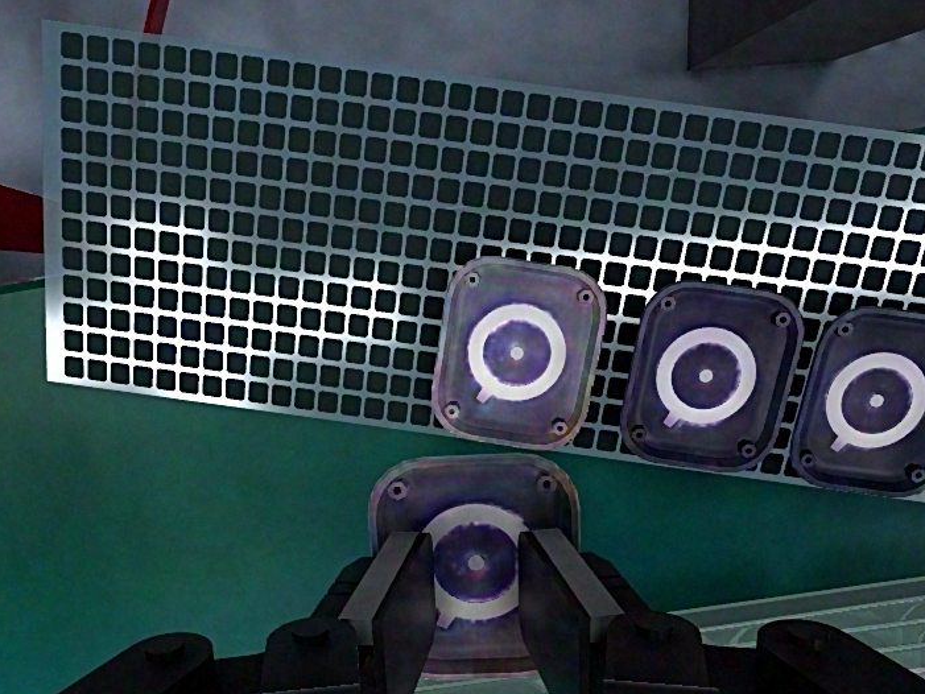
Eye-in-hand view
Measured along the approach axis, the fingertips are short of the dark rounded-square housing at (917,379) by six centimetres.
To face the dark rounded-square housing at (917,379) head-on, the hand should translate ten centimetres to the right and three centimetres up.
